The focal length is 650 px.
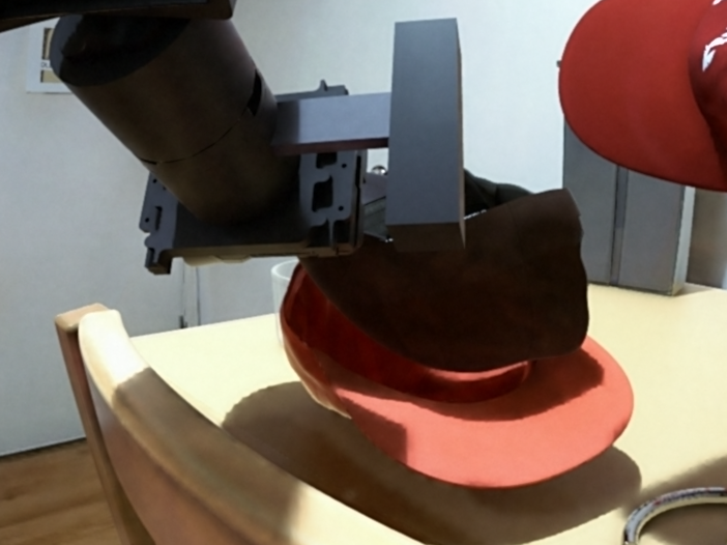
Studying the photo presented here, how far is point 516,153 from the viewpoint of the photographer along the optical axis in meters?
1.277

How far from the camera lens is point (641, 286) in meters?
0.921

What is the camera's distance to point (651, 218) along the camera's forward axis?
896 millimetres

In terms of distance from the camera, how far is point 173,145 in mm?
206

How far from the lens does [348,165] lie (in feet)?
0.888

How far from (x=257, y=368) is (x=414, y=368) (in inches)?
5.61

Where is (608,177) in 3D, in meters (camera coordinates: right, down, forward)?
(0.373, -0.145, 0.929)

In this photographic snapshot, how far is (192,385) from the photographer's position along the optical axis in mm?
510

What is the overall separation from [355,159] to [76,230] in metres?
1.890

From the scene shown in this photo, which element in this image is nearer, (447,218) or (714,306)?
(447,218)

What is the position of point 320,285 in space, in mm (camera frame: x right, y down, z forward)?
(-25, 8, 381)

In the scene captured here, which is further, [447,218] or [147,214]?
[147,214]

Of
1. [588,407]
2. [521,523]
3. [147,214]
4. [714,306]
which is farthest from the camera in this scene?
[714,306]

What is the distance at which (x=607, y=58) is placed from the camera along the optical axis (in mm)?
283

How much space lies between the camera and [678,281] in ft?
3.055

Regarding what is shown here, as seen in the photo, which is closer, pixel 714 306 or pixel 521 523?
pixel 521 523

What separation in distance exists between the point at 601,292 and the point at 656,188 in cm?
17.9

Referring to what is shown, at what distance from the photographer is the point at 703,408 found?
1.546ft

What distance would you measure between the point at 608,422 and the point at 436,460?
0.109 metres

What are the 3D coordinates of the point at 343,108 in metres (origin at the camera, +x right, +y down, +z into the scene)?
(-0.008, -0.062, 0.237)

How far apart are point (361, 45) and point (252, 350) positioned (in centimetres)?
117.4

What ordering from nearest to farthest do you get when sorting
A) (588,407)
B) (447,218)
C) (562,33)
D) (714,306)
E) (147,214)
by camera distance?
(447,218) < (147,214) < (588,407) < (714,306) < (562,33)

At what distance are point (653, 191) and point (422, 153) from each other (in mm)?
785
